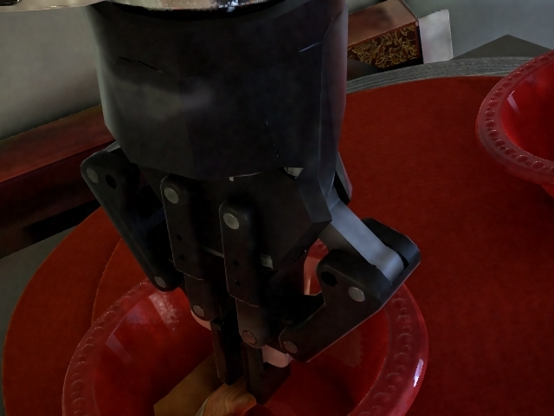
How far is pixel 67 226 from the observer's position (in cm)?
71.7

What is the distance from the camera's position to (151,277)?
1.073 ft

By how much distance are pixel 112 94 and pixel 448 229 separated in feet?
0.885

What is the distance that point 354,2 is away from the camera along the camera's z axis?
2.440ft

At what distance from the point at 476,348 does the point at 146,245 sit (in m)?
0.165

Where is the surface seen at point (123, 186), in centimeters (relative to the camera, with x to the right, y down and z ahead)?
(-5.5, -0.8, 30.4)

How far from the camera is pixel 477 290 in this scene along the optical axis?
423mm

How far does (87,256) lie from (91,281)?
1.07 inches

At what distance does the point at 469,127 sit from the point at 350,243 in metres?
0.315

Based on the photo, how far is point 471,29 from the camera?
2.642 ft

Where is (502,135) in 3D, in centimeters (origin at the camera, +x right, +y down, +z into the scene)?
(11.9, -3.8, 45.3)

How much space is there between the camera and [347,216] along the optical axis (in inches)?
10.40

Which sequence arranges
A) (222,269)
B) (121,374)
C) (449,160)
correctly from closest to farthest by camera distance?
1. (222,269)
2. (121,374)
3. (449,160)

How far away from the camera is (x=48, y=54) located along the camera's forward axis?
65.8 centimetres

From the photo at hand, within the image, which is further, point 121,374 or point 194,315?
point 121,374

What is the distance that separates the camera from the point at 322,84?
0.238 metres

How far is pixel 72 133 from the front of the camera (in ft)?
2.182

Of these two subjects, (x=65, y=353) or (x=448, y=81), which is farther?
(x=448, y=81)

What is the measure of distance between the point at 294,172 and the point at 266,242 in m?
0.035

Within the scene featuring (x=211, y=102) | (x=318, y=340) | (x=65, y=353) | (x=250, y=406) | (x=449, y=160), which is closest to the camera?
(x=211, y=102)

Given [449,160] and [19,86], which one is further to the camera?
[19,86]

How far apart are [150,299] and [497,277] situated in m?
0.172

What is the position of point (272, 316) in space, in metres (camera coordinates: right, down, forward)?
(-0.002, 0.038, 0.304)
